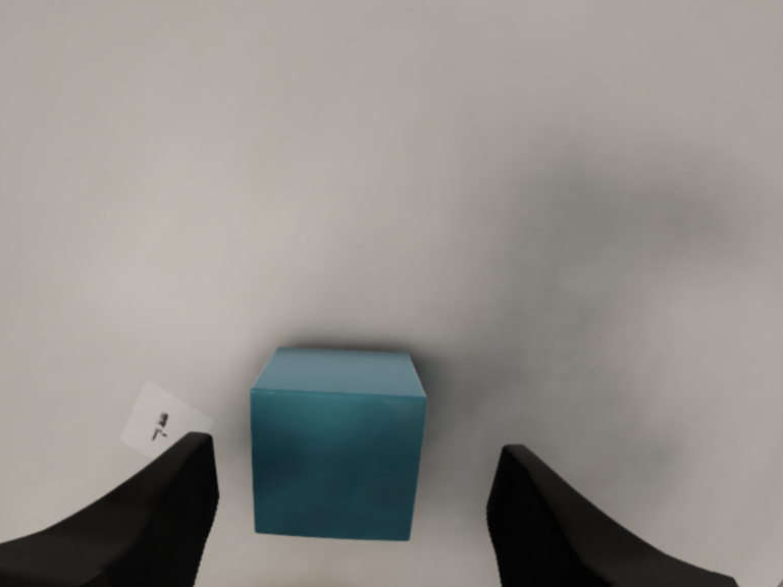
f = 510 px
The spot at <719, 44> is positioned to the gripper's right.
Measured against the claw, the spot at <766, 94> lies right.
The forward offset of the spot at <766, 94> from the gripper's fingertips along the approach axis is 5.5cm.
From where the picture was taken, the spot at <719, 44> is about 11.6cm away.
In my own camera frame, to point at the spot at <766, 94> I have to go up.
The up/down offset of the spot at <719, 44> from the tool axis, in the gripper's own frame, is 12.8cm up.
